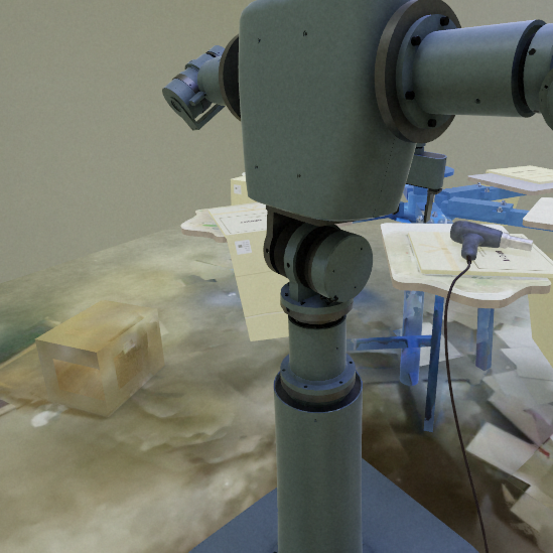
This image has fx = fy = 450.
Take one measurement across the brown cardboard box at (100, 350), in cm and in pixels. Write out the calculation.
True size ≈ 47.9 cm
Edge pixels: (78, 313), (128, 398)
Size in pixels = √((128 - 78)² + (398 - 313)²) = 99 px
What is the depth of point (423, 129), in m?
0.56
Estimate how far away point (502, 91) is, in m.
0.44
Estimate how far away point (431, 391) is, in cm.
181.6
